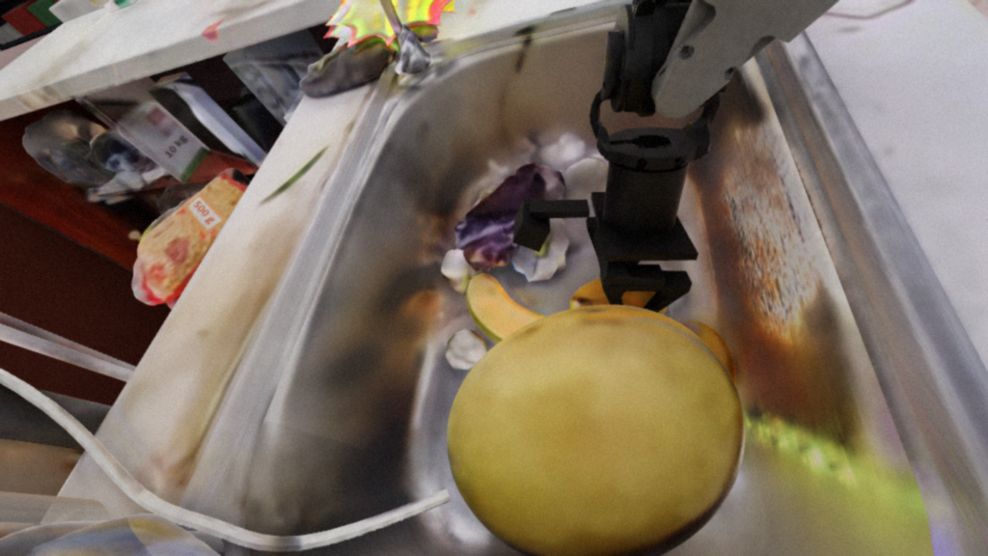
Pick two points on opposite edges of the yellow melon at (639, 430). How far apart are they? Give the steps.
Real span ≈ 18.6 cm
Edge pixels: (447, 430), (744, 430)
Span in pixels = 744 - 447 = 297 px
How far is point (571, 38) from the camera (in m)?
0.375
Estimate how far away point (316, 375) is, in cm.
27.4
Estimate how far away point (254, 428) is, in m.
0.230
